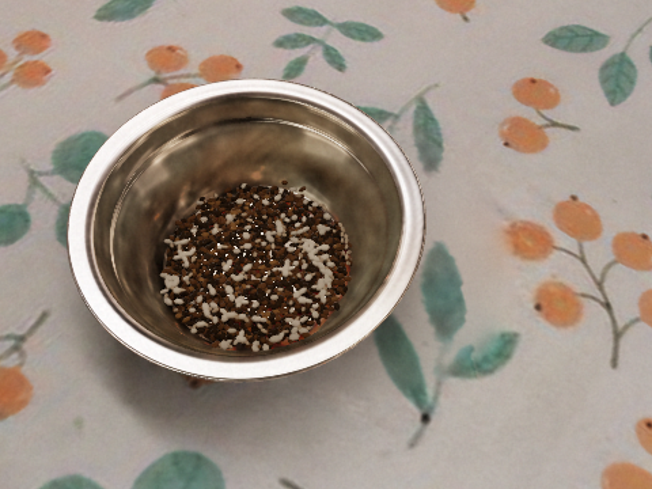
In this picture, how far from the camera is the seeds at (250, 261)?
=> 30 cm
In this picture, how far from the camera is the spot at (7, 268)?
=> 30 cm
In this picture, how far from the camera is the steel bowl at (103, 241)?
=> 26 cm
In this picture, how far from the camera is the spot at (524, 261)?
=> 30 cm
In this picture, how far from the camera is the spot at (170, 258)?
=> 30 cm
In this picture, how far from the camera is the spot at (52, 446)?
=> 26 cm
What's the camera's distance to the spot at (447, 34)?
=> 37 cm
